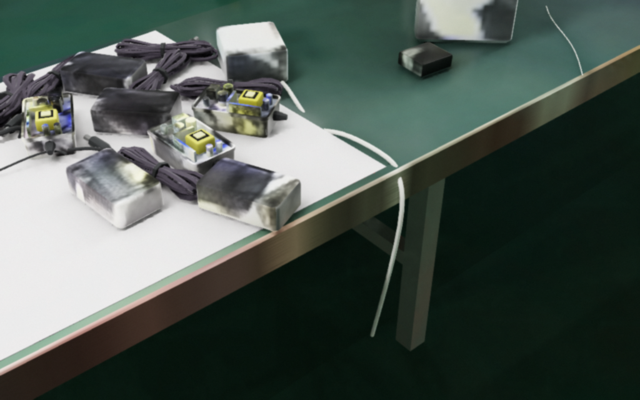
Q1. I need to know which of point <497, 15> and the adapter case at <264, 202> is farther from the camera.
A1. point <497, 15>

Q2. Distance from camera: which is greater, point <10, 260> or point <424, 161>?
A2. point <424, 161>

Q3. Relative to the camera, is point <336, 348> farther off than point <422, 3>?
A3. yep

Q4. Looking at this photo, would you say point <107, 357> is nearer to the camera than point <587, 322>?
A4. yep

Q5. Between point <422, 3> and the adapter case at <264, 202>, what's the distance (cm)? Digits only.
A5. 34

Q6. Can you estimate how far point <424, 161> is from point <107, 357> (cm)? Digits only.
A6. 29

